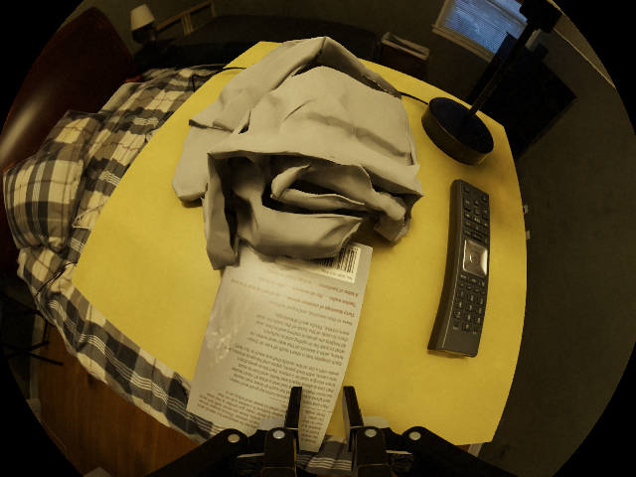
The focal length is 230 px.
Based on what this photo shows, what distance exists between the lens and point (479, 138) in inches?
9.93

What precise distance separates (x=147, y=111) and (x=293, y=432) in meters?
1.310

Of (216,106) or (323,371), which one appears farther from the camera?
(216,106)

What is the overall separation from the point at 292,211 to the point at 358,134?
8.1cm

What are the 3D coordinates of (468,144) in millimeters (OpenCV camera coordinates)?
(200, -124, 242)

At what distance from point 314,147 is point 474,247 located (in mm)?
186

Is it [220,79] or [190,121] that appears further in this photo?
[220,79]

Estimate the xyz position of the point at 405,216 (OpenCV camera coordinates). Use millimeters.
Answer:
(88, -22, 220)

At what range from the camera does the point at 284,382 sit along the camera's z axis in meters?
0.139

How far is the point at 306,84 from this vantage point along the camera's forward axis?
141 millimetres

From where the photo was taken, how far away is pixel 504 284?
210 millimetres

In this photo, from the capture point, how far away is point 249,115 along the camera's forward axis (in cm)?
14.4

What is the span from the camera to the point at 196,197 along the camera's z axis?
0.200m

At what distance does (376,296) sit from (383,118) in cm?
16.4

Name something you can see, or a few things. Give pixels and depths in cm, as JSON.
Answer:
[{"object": "table lamp", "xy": [453, 117], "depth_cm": 26.0}, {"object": "plaid pillow", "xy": [62, 189], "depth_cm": 49.1}, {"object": "black remote control", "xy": [458, 331], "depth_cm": 16.5}, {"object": "crumpled grey cloth", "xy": [320, 116], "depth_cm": 13.6}]

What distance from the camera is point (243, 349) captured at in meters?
0.146

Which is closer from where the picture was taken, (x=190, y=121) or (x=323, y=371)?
(x=323, y=371)

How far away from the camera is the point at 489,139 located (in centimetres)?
25.6
